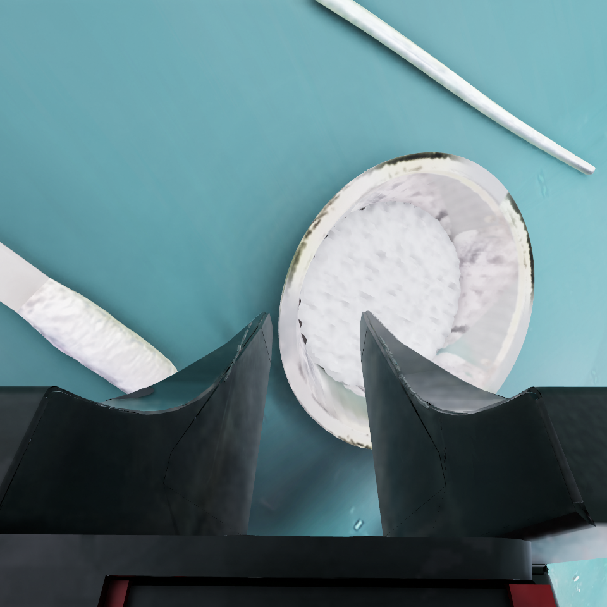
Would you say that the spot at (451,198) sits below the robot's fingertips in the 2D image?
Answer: Nope.
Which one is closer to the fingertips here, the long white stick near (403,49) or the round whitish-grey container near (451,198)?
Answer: Closest is the round whitish-grey container.
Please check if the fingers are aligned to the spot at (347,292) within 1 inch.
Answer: Nope
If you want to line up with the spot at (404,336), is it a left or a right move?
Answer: The spot at (404,336)? right.
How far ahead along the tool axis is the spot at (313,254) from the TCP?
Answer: 0.9 inches ahead.
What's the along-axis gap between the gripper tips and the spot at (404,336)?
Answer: Still 1.2 inches.
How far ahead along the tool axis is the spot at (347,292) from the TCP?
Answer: Estimated 1.5 inches.
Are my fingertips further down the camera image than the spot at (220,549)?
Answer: Nope.
